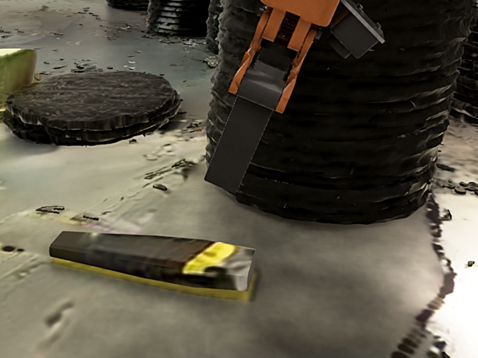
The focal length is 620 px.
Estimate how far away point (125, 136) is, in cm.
69.0
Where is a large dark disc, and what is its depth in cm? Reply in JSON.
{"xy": [78, 134], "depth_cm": 68.3}
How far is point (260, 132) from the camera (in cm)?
36.3
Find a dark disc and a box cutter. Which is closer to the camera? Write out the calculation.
Dark disc: pixel (94, 96), depth ≈ 74.8 cm
Box cutter: pixel (239, 267), depth ≈ 42.6 cm
Compare the depths: 42.6 < 74.8
Answer: box cutter
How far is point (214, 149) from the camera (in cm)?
57.5
